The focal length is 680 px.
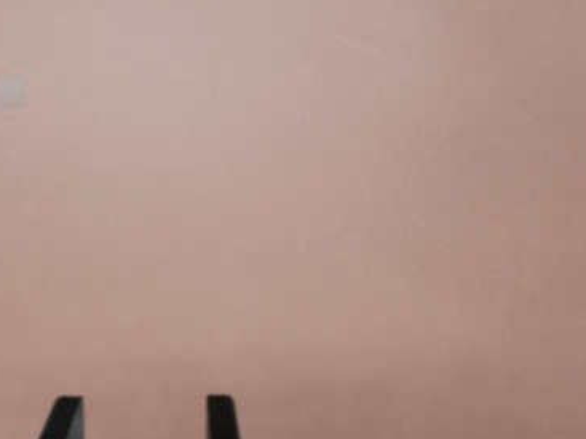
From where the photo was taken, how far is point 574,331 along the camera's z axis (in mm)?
548

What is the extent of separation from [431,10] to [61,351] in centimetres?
37.7

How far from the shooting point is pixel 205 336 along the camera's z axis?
51.6 centimetres

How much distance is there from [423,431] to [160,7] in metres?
0.377

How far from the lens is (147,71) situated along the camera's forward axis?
1.621 ft

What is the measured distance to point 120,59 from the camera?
49.1cm

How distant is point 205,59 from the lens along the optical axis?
0.499m

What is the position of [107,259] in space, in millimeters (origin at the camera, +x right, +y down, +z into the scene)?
(-142, 31, 502)

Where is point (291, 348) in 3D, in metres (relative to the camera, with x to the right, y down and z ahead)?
(-0.003, 0.099, 0.524)

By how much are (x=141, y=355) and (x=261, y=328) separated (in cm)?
9.5

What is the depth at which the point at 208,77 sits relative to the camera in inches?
19.69

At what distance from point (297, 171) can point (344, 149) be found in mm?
38

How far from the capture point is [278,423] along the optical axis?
52.8cm

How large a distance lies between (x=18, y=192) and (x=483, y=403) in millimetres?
387

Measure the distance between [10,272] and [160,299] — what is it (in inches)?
4.67

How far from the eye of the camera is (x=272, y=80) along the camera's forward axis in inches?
19.92

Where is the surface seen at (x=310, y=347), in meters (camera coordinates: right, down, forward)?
(0.011, 0.097, 0.526)

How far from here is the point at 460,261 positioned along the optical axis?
1.751 ft
